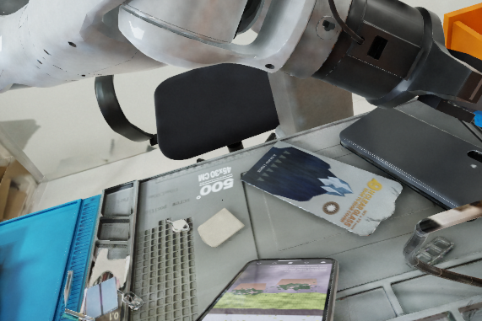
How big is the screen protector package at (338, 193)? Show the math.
True size ~ 16.3 cm
Endpoints: (254, 164), (393, 213)
Size in pixels = sqrt((393 - 254)**2 + (213 - 164)**2) = 147 px
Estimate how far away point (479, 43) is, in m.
0.603
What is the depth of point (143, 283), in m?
0.381
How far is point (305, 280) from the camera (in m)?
0.290
